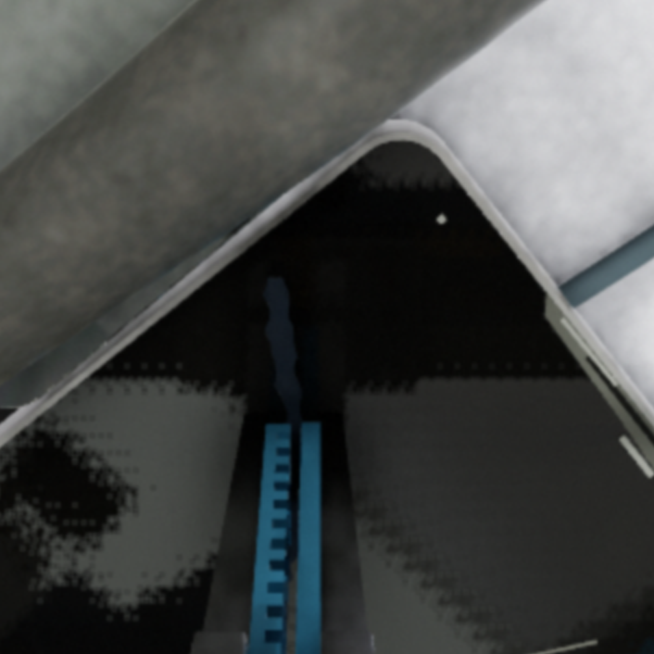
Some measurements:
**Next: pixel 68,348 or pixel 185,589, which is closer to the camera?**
Pixel 68,348

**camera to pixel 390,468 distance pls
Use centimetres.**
17 cm

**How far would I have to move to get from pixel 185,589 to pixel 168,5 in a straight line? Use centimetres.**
10 cm

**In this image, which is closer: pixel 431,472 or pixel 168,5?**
Pixel 168,5

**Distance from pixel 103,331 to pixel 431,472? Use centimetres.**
6 cm

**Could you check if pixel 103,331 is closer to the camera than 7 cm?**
No

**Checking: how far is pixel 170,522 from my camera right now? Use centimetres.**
17 cm

